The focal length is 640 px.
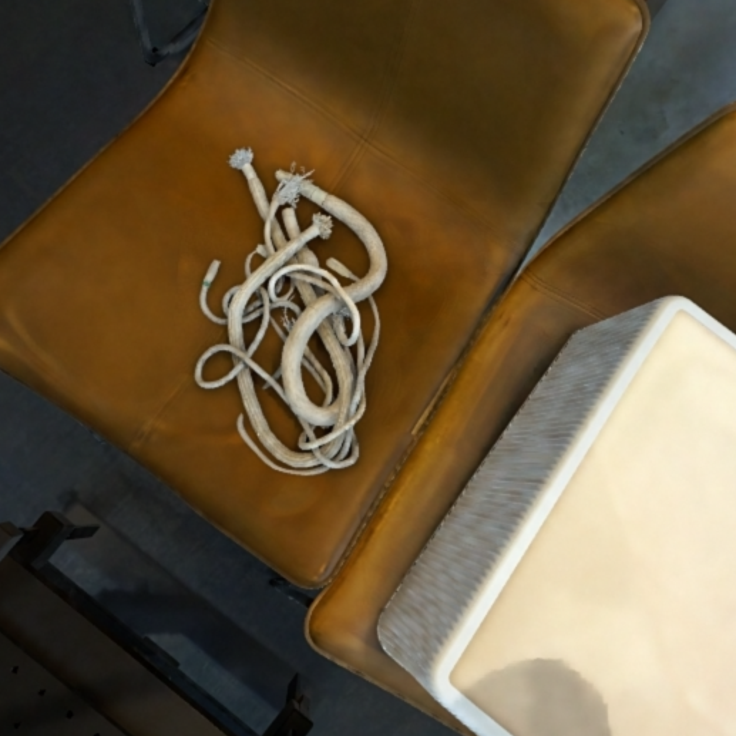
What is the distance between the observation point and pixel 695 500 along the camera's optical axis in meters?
0.488

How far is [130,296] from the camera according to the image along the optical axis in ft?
2.114

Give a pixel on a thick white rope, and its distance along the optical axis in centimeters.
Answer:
(296, 348), 60.7 centimeters

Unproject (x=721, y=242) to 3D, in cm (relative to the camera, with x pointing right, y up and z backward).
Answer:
(29.1, 10.4, -53.9)

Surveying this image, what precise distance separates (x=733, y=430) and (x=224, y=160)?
1.799 ft

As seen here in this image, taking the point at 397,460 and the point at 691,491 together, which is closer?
the point at 691,491

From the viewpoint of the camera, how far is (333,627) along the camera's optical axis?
0.574 m

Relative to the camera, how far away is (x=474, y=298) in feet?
2.192

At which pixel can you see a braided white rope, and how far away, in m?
[254,281], 0.637 m

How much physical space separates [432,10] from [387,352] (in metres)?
0.308

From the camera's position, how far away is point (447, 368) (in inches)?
25.68

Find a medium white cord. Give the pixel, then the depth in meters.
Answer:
(276, 200), 0.673 meters

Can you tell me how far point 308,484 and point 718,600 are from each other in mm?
340

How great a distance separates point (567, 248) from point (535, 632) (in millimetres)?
346

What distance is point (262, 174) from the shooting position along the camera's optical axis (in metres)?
0.699

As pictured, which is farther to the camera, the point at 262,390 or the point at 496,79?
the point at 262,390

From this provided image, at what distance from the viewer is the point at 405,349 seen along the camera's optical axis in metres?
0.652

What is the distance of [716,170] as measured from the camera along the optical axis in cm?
48.0

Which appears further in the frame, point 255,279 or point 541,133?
point 255,279

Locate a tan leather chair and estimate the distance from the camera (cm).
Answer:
(480, 49), 53.8 cm

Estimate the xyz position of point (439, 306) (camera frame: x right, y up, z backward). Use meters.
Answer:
(0.073, 0.063, -0.668)
